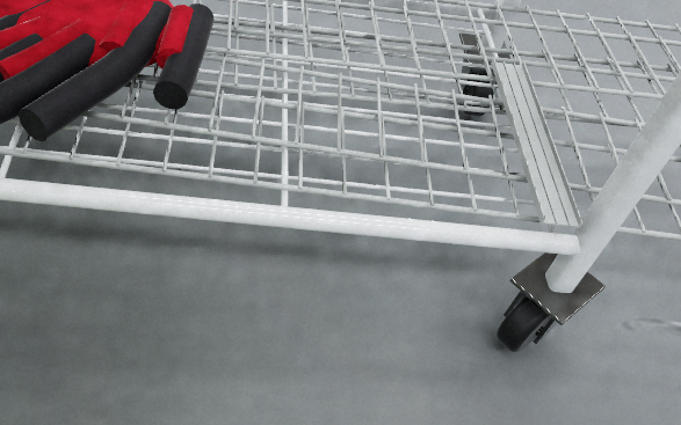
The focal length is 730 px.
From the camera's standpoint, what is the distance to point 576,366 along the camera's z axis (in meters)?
0.514

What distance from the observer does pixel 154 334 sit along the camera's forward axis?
462 mm

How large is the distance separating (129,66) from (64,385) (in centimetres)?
19.5

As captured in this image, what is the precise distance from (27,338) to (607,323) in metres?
0.401

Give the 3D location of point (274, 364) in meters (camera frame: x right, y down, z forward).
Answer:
(-0.043, 0.097, 0.466)

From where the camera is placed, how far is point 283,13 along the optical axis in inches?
21.78

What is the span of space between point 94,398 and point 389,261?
0.753ft

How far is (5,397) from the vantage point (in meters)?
0.413

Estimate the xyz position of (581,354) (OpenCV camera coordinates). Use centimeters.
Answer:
(16.6, 9.9, 52.1)

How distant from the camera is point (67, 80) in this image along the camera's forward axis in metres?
0.396

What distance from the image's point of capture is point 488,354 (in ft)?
1.657

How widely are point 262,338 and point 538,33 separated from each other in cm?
31.6

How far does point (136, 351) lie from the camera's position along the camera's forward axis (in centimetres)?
45.1

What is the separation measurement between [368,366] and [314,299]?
6.0 centimetres

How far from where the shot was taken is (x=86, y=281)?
1.565 ft

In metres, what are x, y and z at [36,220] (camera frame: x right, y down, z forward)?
(-0.216, 0.006, 0.502)

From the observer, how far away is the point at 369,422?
453 mm
